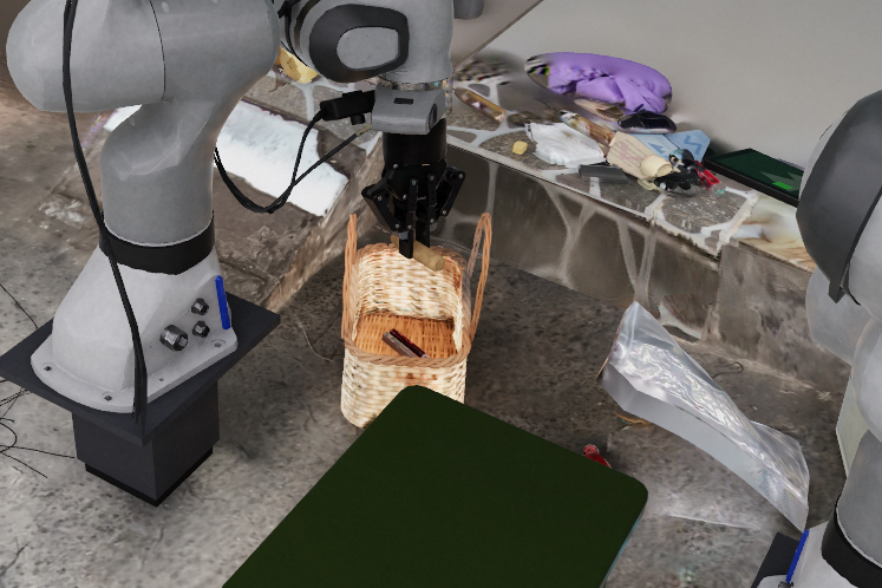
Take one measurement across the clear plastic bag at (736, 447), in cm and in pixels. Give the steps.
Real size: about 28.8 cm
Edges: (613, 341), (808, 510)
Size in the image = sqrt((808 - 613)^2 + (510 - 341)^2) = 258 px
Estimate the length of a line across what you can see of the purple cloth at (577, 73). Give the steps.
Real size: about 21.8 cm
Edges: (526, 61), (671, 95)
Size in the image = sqrt((671 - 526)^2 + (95 - 61)^2) = 149 px
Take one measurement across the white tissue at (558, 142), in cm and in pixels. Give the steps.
Real size: about 8.9 cm
Edges: (533, 142), (596, 142)
Size in the image = 596 - 533 = 63 px
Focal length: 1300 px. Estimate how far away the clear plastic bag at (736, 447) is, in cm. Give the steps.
Distance from the camera = focal length * real size / size in the image = 1300 * 28.8 / 258 = 145.1 cm
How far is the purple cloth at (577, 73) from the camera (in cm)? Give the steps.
Distance from the camera = focal length * real size / size in the image = 1300 * 21.8 / 149 = 190.2 cm
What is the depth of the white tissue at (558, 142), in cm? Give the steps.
Distance from the camera = focal length * real size / size in the image = 1300 * 8.9 / 63 = 183.7 cm
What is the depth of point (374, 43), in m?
1.371
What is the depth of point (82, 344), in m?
1.299
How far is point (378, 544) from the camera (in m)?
1.176
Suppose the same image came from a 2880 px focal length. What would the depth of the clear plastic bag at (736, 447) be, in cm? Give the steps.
Distance from the camera = focal length * real size / size in the image = 2880 * 28.8 / 258 = 321.5 cm
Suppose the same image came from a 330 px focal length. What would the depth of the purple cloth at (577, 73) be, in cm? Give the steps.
Distance from the camera = focal length * real size / size in the image = 330 * 21.8 / 149 = 48.3 cm
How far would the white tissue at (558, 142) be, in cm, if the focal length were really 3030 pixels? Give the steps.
Distance from the camera = focal length * real size / size in the image = 3030 * 8.9 / 63 = 428.0 cm
